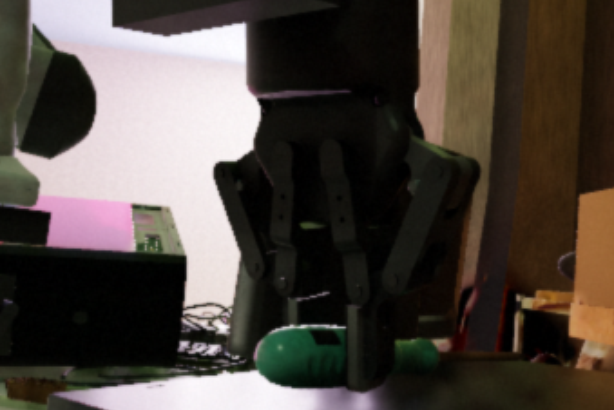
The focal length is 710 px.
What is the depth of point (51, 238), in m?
1.006
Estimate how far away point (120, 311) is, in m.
0.979
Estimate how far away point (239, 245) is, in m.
0.330
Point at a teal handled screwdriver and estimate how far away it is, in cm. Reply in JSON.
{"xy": [305, 343], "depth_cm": 28.3}
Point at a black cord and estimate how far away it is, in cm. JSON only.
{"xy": [180, 367], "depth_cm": 104.5}
